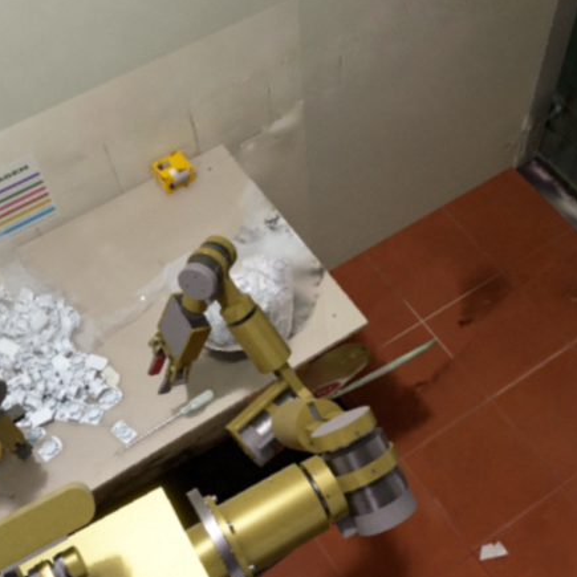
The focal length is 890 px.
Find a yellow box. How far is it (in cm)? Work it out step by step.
Position in the image: (173, 175)
Edges: (156, 181), (189, 164)
Apparent span = √((189 − 156)² + (181 − 164)²) = 37 px
True span ≈ 8.9 cm
Distance from the camera = focal length × true span ÷ apparent span = 890 × 8.9 ÷ 37 = 214.1 cm
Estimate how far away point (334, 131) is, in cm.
240.5
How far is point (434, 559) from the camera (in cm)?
246.6
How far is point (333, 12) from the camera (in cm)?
206.1
